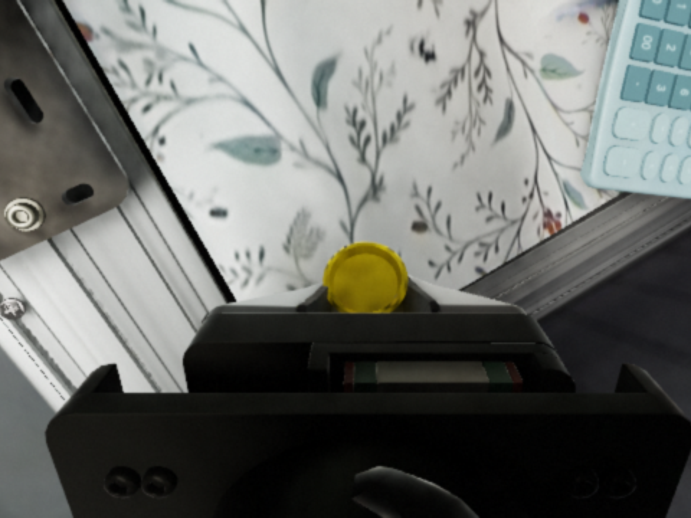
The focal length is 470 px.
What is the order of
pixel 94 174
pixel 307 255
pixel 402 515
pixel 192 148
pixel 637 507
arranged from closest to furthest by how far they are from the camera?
pixel 402 515 < pixel 637 507 < pixel 94 174 < pixel 192 148 < pixel 307 255

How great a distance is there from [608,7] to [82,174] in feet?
0.926

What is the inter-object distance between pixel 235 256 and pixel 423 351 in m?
0.158

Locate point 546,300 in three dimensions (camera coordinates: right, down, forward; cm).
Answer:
(16.1, 3.3, 36.8)

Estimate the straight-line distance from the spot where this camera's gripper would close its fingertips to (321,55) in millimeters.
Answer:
116

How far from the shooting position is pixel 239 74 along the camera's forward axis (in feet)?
0.677

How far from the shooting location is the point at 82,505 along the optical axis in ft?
0.267

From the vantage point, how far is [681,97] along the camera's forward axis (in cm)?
26.6

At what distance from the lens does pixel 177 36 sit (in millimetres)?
195

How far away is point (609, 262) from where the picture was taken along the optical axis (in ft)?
1.248

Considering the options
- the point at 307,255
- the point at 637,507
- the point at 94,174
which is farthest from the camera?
the point at 307,255

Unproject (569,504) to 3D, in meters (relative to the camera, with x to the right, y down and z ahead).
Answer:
(0.038, 0.042, 0.078)

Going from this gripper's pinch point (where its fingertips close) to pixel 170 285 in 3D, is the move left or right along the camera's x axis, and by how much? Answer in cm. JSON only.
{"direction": "left", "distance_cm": 9.1}

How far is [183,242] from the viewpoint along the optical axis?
0.220 m

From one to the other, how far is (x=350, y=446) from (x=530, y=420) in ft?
0.092

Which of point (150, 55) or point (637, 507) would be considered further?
point (150, 55)

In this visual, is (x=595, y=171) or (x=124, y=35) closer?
(x=124, y=35)

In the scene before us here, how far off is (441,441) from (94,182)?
16.4cm

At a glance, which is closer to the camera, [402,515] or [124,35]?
[402,515]

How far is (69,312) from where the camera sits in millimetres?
210

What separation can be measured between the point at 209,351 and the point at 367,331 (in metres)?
0.030

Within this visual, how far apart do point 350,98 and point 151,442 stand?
0.186m

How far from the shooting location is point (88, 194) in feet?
0.662

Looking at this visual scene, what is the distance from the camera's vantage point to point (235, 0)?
199mm

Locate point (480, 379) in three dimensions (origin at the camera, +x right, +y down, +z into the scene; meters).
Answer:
(0.023, 0.020, 0.079)

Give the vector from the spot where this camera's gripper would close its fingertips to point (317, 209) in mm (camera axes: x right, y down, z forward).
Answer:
(-22, -38, 57)

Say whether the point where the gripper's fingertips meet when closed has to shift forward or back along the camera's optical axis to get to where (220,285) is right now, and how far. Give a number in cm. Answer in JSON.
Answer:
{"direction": "forward", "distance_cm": 6.8}
